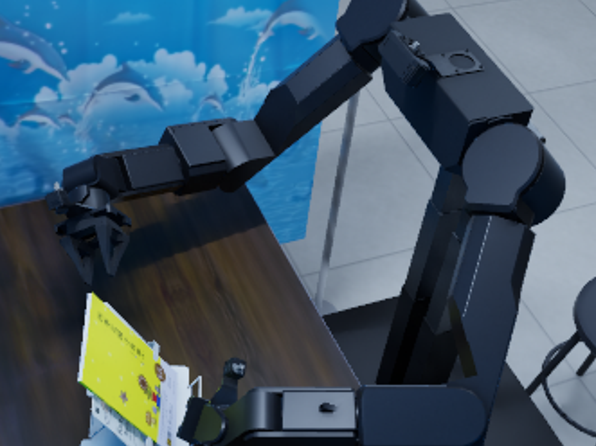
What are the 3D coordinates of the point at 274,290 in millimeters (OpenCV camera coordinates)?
(-43, 125, 1665)

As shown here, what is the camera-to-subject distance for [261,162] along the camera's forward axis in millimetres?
1663

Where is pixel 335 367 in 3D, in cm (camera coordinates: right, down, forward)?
(6.5, 25.0, 155.1)

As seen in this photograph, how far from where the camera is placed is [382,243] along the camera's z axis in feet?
9.31

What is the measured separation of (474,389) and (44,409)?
68.9 cm

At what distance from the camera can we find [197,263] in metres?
1.70

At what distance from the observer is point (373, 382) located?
213.8cm

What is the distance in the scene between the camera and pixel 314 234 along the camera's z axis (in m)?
2.84

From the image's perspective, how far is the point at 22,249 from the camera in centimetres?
167.8

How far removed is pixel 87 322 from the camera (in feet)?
4.31

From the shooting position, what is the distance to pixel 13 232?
5.594 feet

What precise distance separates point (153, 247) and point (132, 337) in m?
0.33

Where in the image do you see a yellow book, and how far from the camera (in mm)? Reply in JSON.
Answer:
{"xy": [107, 353], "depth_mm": 1323}

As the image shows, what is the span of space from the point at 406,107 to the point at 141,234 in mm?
576

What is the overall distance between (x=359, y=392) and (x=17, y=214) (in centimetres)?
85.0
